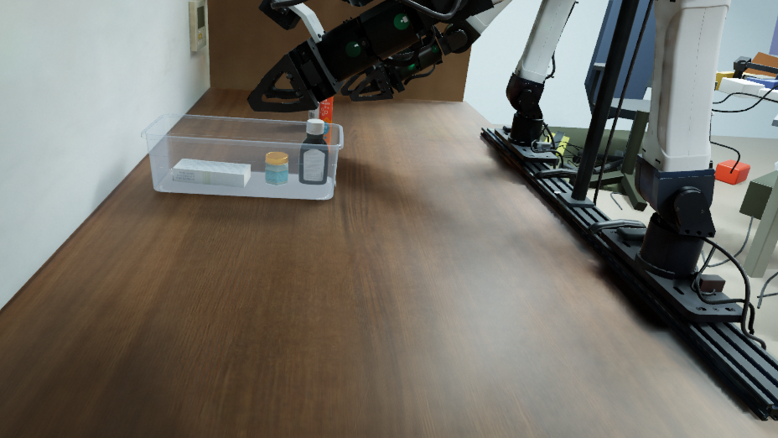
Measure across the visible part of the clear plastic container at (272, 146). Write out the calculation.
Real size ≈ 29.5 cm
Edge pixels: (148, 152), (336, 161)
Size in pixels = √((336 − 148)² + (161 − 152)²) = 188 px
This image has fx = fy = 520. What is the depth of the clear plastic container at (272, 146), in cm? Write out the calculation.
Depth = focal length × real size ÷ size in pixels = 520 × 29.5 ÷ 188 = 81.6 cm
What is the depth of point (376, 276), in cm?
66.3
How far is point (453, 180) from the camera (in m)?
1.00
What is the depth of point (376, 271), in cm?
67.4
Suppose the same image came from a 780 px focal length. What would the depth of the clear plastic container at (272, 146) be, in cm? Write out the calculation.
Depth = focal length × real size ÷ size in pixels = 780 × 29.5 ÷ 188 = 122.4 cm
